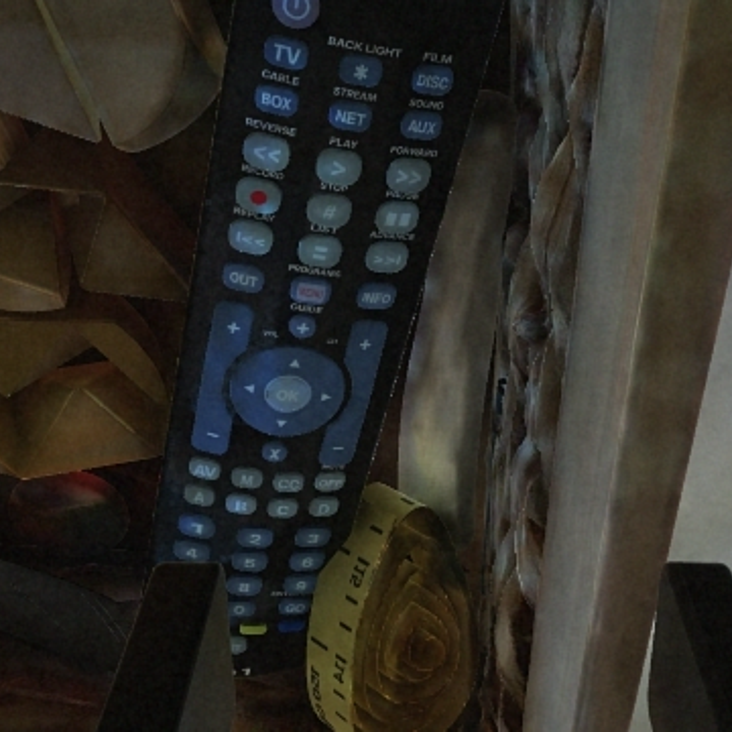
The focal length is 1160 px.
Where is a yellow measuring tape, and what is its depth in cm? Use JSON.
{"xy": [375, 586], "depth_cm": 29.0}
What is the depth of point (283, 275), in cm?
23.9
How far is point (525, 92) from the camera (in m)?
0.234
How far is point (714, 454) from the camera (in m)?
0.326
